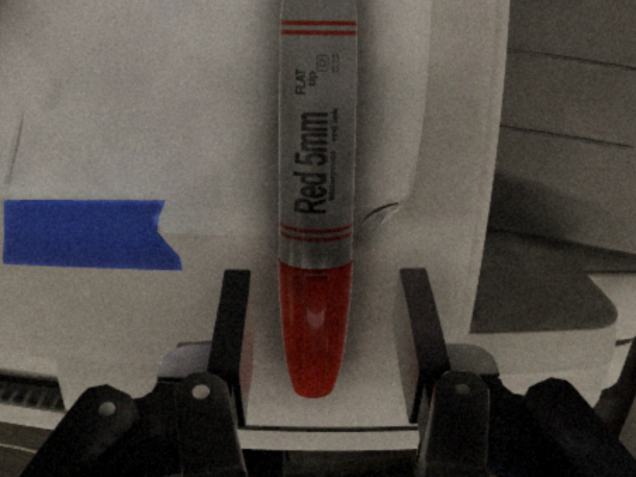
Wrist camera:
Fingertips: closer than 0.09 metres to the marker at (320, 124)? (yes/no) Yes.
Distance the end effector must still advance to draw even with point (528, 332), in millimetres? 23 millimetres from the fingertips.
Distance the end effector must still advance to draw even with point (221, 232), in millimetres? Roughly 26 millimetres.
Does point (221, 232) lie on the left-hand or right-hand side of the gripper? Pretty sure it's left.
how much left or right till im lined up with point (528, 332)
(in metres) Something like 0.079 metres right.
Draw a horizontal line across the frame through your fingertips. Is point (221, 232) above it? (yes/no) Yes.
